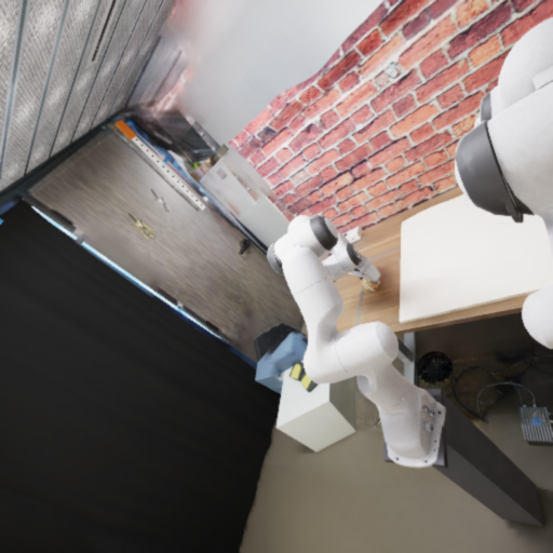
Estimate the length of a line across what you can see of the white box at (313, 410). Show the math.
Actual size ≈ 50.6 cm
Endpoints: (279, 405), (356, 417)
Size in pixels = sqrt((356 - 279)^2 + (417 - 405)^2) = 78 px
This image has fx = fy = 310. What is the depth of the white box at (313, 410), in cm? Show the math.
Depth = focal length * actual size / size in pixels = 310 * 50.6 / 78 = 201.1 cm
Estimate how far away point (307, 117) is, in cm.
146.1
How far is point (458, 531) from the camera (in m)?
1.367
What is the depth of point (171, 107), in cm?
233.4
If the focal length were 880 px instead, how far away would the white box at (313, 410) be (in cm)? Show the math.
Depth = focal length * actual size / size in pixels = 880 * 50.6 / 78 = 570.9 cm
